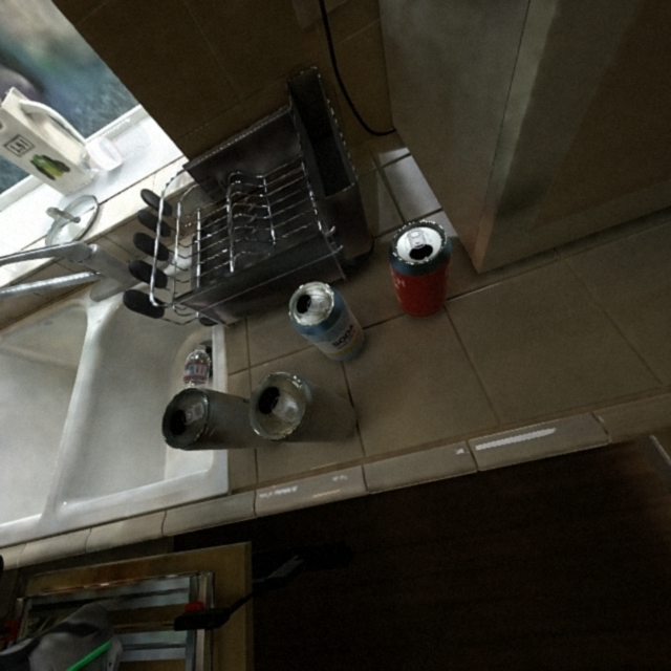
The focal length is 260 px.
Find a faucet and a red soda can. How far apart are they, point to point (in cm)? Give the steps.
Faucet: at (115, 285), depth ≈ 62.9 cm
Red soda can: at (427, 244), depth ≈ 26.8 cm
Offset in the image plane ≈ 62.6 cm
Depth offset = 62.9 - 26.8 = 36.1 cm
Distance = √(offset in the image plane² + depth offset²) = √(62.6² + 36.1²) = 72.3 cm
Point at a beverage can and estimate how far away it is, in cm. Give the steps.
Position in the image: (192, 407)
Opposite edges: (221, 392), (221, 449)
Span in pixels = 449 - 392 = 57 px
Physical span ≈ 5.8 cm
Distance from the camera = focal length × physical span / span in pixels = 260 × 5.8 / 57 = 26.5 cm
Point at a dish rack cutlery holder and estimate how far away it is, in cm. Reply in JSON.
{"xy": [322, 122], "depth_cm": 47.8}
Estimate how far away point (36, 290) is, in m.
0.530
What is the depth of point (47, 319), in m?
0.724
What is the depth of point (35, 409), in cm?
79.5
